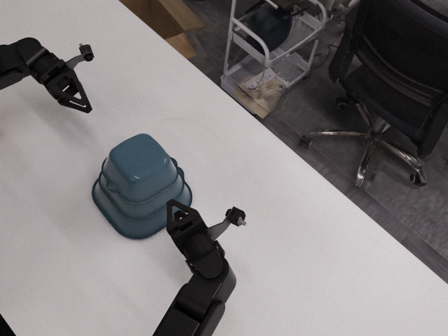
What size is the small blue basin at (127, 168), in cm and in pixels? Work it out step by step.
Actual span ≈ 15.4 cm
Edges: (108, 189), (165, 151)
Span in the image = sqrt((165 - 108)^2 + (189 - 151)^2) = 69 px
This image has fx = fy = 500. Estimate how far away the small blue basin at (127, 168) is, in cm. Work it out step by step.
Depth = focal length * actual span / span in the image = 500 * 15.4 / 69 = 111.6 cm
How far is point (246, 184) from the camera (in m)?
1.29
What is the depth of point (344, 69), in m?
1.95
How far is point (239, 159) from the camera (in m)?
1.33
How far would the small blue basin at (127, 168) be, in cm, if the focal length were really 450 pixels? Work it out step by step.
Depth = focal length * actual span / span in the image = 450 * 15.4 / 69 = 100.4 cm
